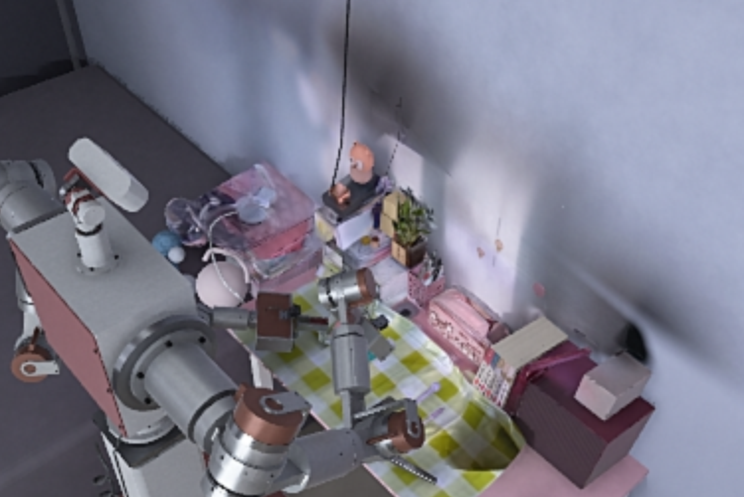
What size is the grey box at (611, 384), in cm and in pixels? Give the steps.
True span: about 14.1 cm
Opposite edges: (584, 405), (640, 364)
Span in pixels = sqrt((640 - 584)^2 + (405 - 364)^2) = 69 px
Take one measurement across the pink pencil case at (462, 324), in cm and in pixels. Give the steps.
True span: about 11.6 cm
Opposite edges: (449, 342), (478, 306)
Span in pixels = sqrt((478 - 449)^2 + (342 - 306)^2) = 46 px
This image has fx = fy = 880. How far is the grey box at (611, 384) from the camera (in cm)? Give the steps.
Depth = focal length * true span / span in pixels = 880 * 14.1 / 69 = 179.8 cm
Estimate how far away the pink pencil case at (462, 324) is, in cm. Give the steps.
Depth = focal length * true span / span in pixels = 880 * 11.6 / 46 = 221.9 cm
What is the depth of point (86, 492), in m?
2.190
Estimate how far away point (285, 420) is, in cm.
123.5
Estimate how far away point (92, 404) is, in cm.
212.8
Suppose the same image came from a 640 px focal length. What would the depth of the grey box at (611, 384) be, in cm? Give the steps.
Depth = focal length * true span / span in pixels = 640 * 14.1 / 69 = 130.8 cm
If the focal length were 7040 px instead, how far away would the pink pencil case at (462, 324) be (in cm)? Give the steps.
Depth = focal length * true span / span in pixels = 7040 * 11.6 / 46 = 1775.3 cm
